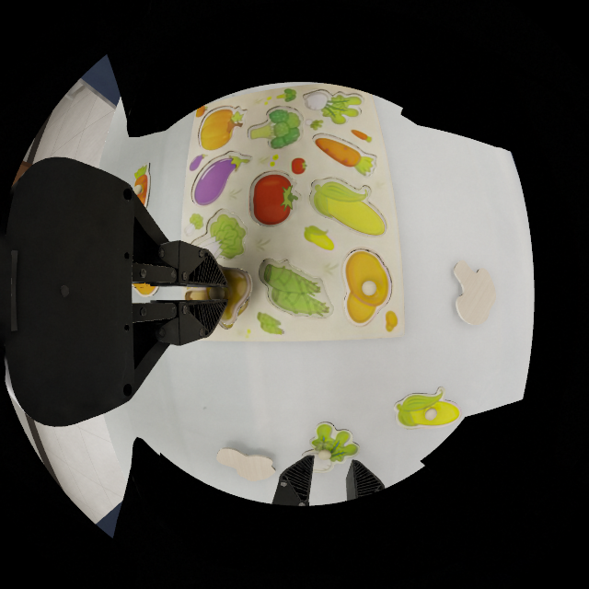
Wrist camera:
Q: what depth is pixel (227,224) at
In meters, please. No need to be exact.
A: around 0.24 m
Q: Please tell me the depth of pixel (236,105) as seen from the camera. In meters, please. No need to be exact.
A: around 0.24 m
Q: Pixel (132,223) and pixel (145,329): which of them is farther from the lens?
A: pixel (145,329)
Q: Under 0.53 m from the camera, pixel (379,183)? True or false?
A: true
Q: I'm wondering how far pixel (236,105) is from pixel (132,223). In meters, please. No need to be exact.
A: around 0.26 m
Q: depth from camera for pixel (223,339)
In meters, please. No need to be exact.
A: around 0.24 m
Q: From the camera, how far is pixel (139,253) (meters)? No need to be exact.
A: around 0.11 m
